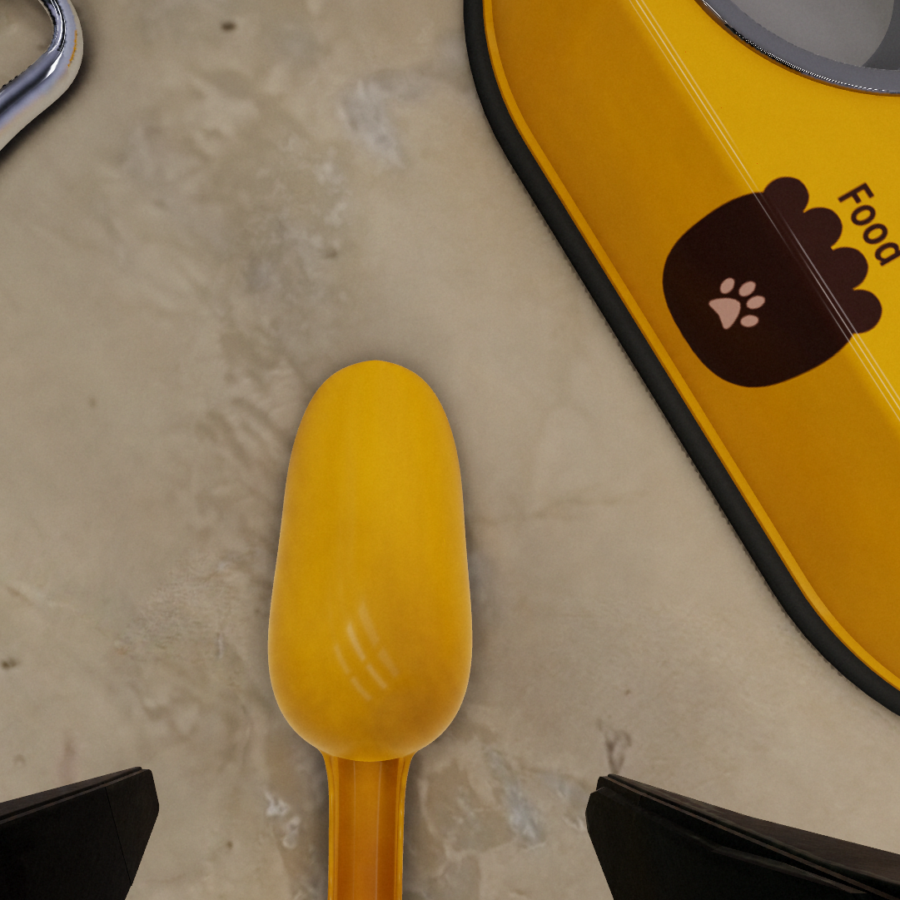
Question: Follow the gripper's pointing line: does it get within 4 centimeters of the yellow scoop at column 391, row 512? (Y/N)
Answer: Y

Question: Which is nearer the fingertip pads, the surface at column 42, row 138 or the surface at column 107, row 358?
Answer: the surface at column 107, row 358

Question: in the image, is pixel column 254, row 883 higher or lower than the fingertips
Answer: lower

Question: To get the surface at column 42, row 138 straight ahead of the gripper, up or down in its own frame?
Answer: up

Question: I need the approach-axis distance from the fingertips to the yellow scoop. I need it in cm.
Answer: approximately 6.1 centimeters

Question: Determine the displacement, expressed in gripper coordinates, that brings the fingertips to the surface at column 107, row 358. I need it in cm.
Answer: left by 8.8 centimeters / up by 5.7 centimeters / forward by 11.1 centimeters

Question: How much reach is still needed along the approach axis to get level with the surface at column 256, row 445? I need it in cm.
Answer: approximately 9.8 centimeters

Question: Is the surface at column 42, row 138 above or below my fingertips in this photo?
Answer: above

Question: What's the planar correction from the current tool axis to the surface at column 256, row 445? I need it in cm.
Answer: left by 3.8 centimeters / up by 3.1 centimeters

